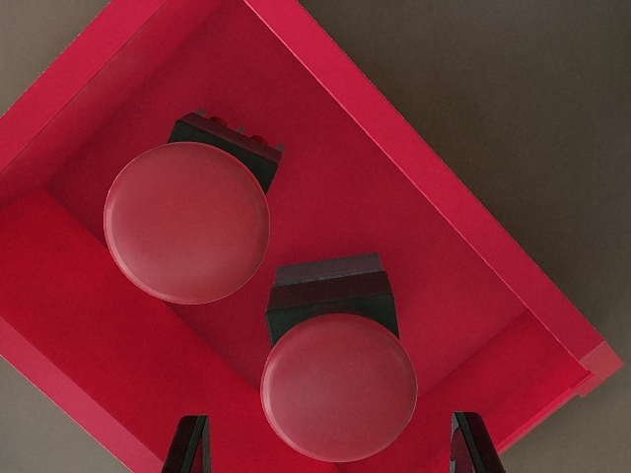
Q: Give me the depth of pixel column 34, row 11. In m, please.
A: Approx. 0.238 m.
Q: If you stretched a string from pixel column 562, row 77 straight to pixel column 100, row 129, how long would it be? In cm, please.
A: Approx. 15.0 cm.
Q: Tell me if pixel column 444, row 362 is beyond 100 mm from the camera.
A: Yep.
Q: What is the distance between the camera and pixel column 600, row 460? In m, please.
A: Approx. 0.278 m.
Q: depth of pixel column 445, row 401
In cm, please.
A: Approx. 26.1 cm.
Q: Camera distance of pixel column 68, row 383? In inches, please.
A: Approx. 7.4 in.
